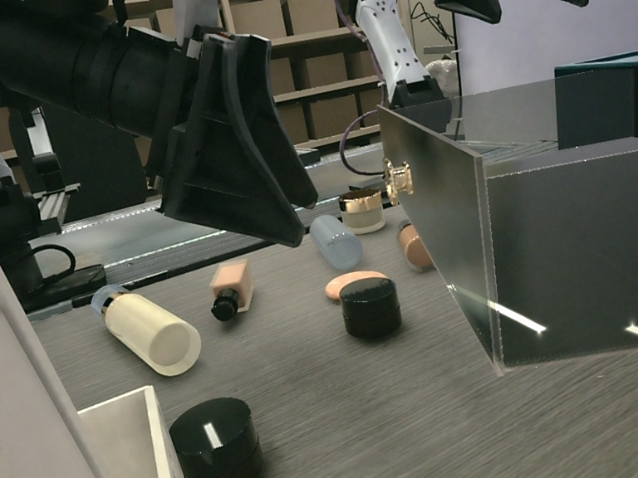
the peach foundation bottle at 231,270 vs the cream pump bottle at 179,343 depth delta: 4.5 inches
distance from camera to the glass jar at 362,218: 24.6 inches
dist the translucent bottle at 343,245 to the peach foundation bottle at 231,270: 4.6 inches
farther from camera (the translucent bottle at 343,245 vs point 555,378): the translucent bottle at 343,245
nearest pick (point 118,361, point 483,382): point 483,382
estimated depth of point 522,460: 9.5 inches
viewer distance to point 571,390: 11.1 inches
